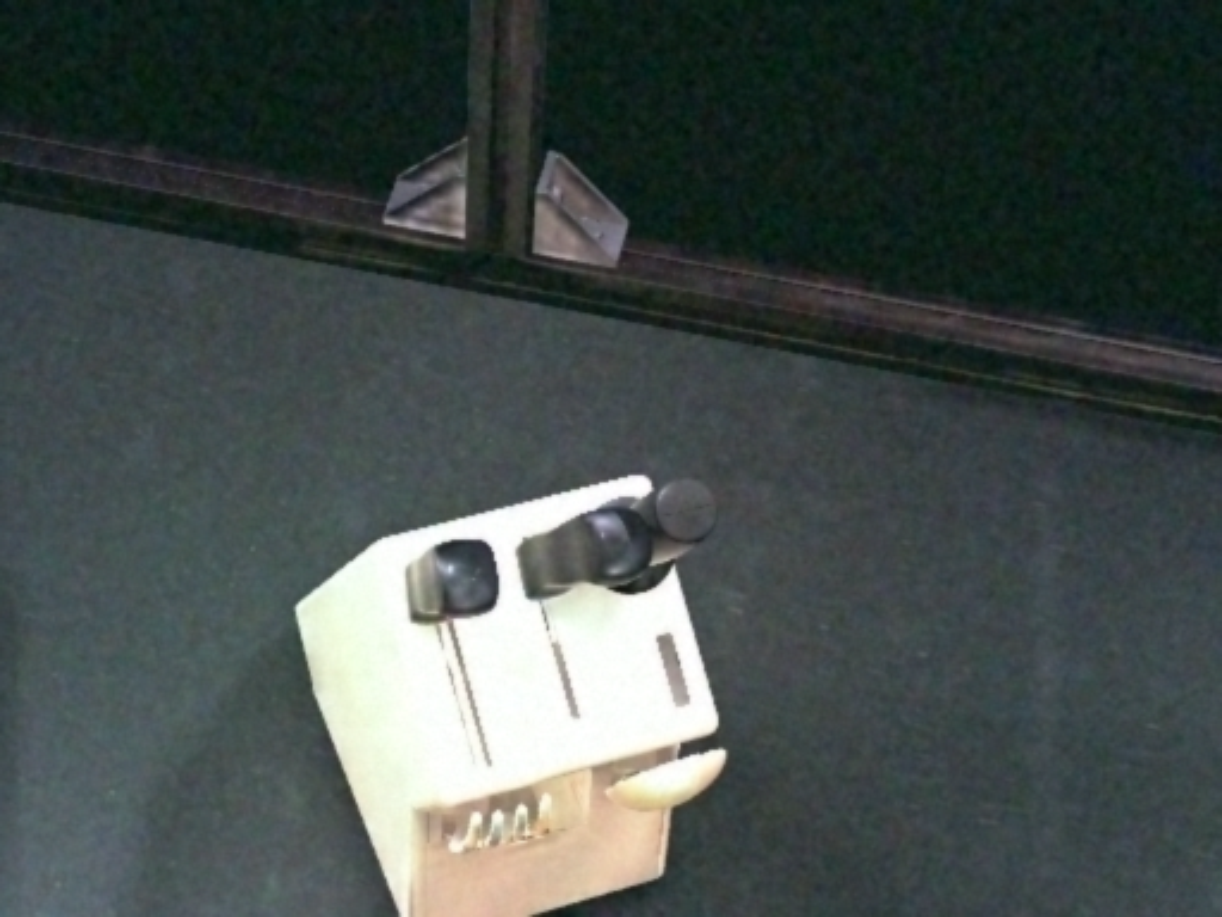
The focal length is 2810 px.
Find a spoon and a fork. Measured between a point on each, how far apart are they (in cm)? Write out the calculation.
Spoon: pixel (688, 779), depth ≈ 67.2 cm
Fork: pixel (488, 827), depth ≈ 68.9 cm
Offset across the image ≈ 5.1 cm
Depth offset = 68.9 - 67.2 = 1.7 cm
Straight-line distance = sqrt(offset across the image^2 + depth offset^2) = sqrt(5.1^2 + 1.7^2) = 5.4 cm
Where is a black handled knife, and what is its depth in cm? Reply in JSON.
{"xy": [433, 576], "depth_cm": 62.3}
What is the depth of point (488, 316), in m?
0.899
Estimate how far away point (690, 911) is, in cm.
75.9
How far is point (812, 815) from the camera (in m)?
0.782
